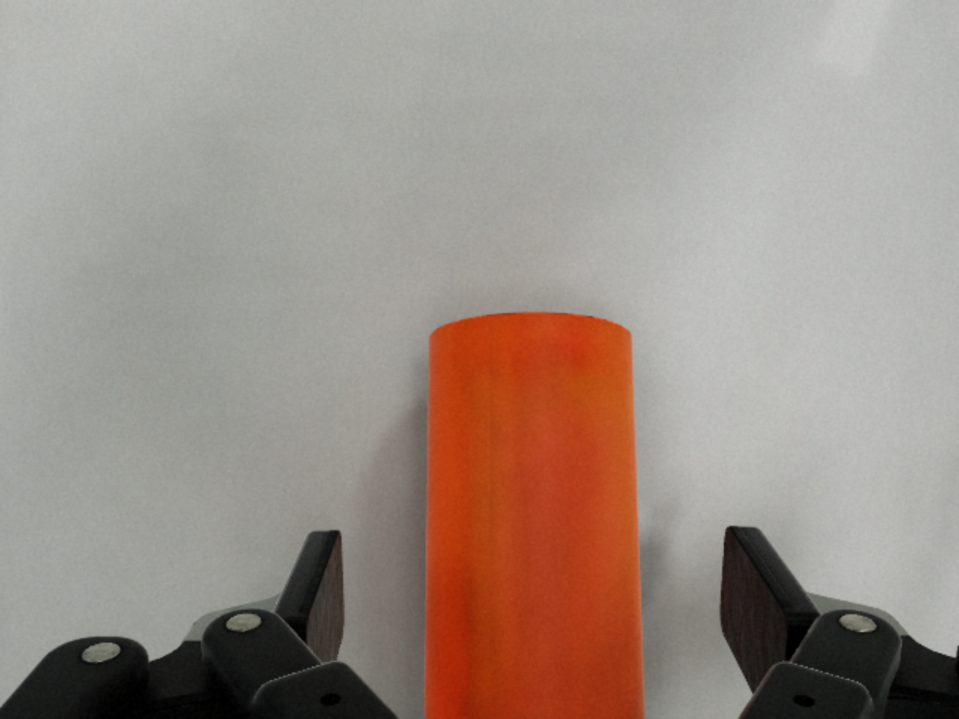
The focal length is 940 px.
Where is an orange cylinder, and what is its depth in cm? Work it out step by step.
Pixel: (528, 502)
Edge pixels: (427, 515), (637, 515)
Apparent size = 637 − 427 = 210 px
Real size ≈ 4.3 cm
Distance from the camera = focal length × real size ÷ apparent size = 940 × 4.3 ÷ 210 = 19.2 cm
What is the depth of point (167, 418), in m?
0.231
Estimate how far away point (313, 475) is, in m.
0.228
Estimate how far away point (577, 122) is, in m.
0.248
